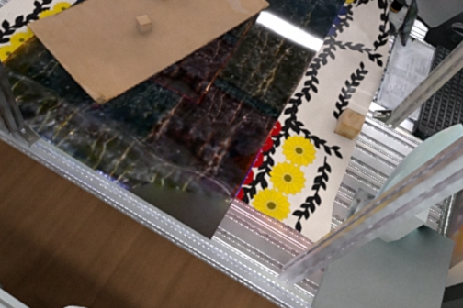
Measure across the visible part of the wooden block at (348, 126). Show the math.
Physical span: about 6.7 cm
Endpoints: (344, 137), (355, 112)
Span in the image = sqrt((355 - 344)^2 + (137 - 112)^2) = 27 px
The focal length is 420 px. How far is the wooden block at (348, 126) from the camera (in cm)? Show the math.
Depth = focal length * physical span / span in the image = 420 * 6.7 / 27 = 104.2 cm
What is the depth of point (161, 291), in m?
1.456
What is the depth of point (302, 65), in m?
1.118
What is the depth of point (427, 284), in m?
0.857
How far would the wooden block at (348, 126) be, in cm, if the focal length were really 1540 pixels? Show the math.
Depth = focal length * physical span / span in the image = 1540 * 6.7 / 27 = 382.1 cm
